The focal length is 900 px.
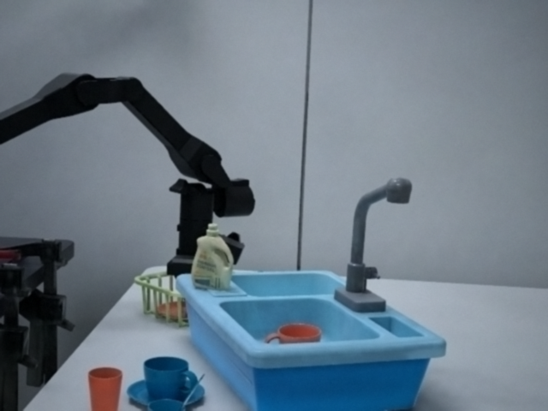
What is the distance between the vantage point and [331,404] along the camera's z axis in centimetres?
111.8

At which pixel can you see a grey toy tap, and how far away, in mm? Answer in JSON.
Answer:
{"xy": [355, 277], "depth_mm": 1283}

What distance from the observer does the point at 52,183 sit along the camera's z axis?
1893mm

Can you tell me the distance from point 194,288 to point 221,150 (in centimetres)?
58.9

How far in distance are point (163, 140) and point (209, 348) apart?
38.5 cm

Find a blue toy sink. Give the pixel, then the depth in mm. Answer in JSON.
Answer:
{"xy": [304, 303], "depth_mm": 1305}

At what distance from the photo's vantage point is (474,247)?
1.864m

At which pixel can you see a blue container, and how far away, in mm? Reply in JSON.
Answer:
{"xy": [165, 378], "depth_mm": 1129}

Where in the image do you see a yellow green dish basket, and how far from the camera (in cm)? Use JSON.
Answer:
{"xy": [143, 283], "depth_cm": 149.8}

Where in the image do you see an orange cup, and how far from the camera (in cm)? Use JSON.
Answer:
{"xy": [110, 378], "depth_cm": 106.8}

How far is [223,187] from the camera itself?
5.019ft

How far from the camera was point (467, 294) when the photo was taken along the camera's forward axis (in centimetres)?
178.1

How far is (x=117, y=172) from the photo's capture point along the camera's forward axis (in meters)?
1.881

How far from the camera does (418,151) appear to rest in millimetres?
1838

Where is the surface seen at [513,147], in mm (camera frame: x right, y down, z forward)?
(486, -117, 1826)

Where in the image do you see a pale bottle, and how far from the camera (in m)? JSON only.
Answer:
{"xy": [210, 259], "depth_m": 1.298}

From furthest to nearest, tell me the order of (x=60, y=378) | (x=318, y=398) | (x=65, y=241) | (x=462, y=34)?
(x=462, y=34) > (x=65, y=241) > (x=60, y=378) > (x=318, y=398)

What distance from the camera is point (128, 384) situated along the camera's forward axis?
1.201 meters

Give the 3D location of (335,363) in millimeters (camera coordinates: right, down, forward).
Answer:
(74, 190, 1082)

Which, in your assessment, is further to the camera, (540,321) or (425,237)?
(425,237)

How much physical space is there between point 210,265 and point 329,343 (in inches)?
10.74

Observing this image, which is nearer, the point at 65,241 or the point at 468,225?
the point at 65,241

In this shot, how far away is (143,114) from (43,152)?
52.1cm
